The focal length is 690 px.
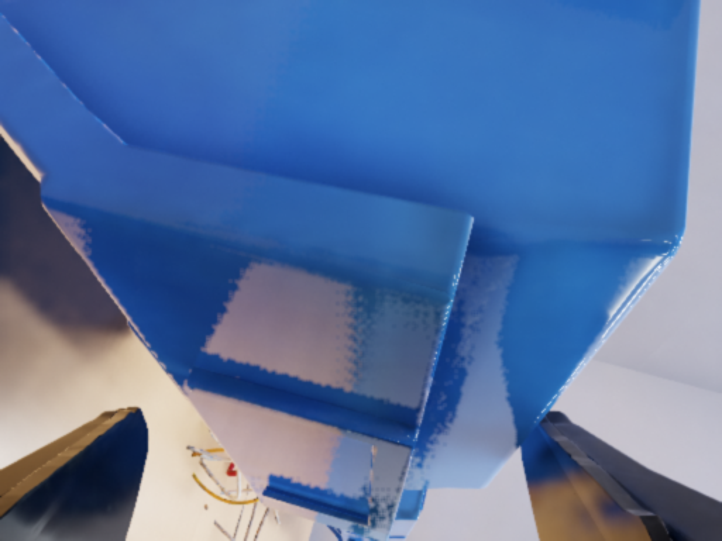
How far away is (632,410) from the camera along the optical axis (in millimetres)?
1024

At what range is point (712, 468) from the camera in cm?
98.4

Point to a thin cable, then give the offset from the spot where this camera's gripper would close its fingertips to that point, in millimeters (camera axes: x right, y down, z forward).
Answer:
(236, 498), offset (-48, 70, 156)

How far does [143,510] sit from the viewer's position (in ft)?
0.857

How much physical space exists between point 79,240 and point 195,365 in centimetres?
2.9

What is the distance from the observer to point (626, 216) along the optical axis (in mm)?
68

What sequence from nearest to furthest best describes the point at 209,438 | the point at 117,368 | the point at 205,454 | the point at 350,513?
the point at 350,513 → the point at 117,368 → the point at 205,454 → the point at 209,438

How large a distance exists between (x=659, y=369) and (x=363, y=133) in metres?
1.066

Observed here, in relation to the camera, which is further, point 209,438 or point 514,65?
point 209,438

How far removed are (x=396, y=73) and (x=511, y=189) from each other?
1.9 cm

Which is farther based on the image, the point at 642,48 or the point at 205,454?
the point at 205,454

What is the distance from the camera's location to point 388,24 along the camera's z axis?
0.080 metres

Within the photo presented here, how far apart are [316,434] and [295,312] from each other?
4.4cm

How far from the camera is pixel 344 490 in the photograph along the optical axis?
0.439 feet

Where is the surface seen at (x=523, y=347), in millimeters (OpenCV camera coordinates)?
(22, 10, 91)

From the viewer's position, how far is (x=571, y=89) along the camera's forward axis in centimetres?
7.6

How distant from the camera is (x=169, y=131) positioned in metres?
0.072

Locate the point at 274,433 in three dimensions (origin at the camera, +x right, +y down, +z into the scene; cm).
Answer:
(-1.3, 2.5, 10.7)
